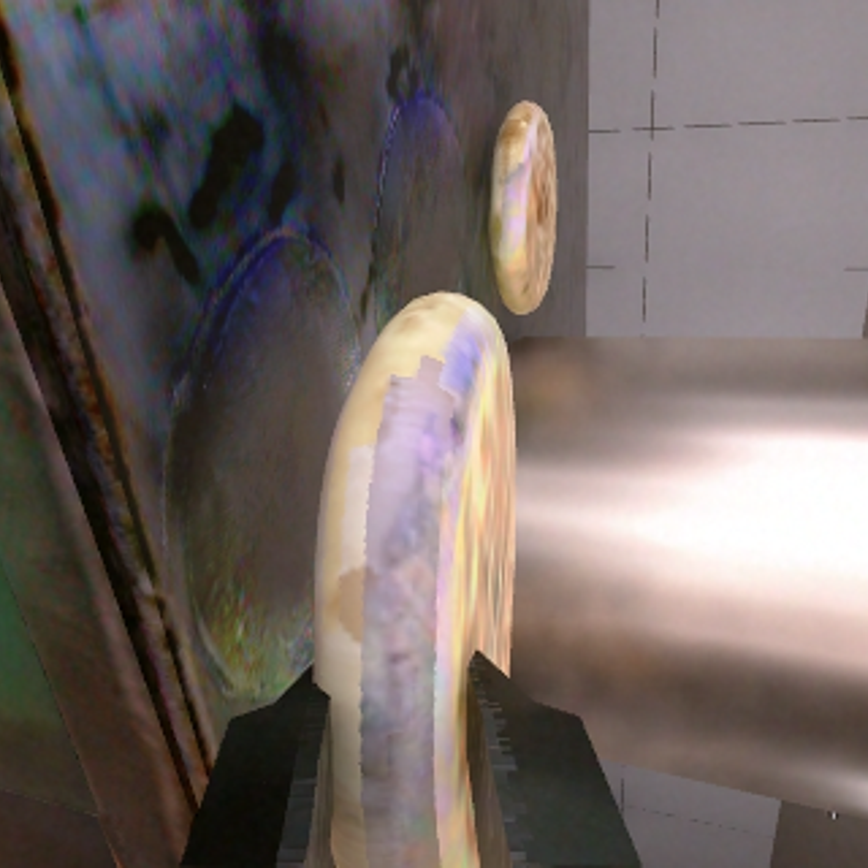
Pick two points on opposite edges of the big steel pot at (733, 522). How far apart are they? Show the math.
Physical span ≈ 25.1 cm
Edges: (755, 336), (759, 794)
Span in the image = √((759 − 755)² + (794 − 336)²) = 458 px
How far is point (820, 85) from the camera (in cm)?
158.7
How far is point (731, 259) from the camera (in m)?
1.787
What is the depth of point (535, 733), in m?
0.101
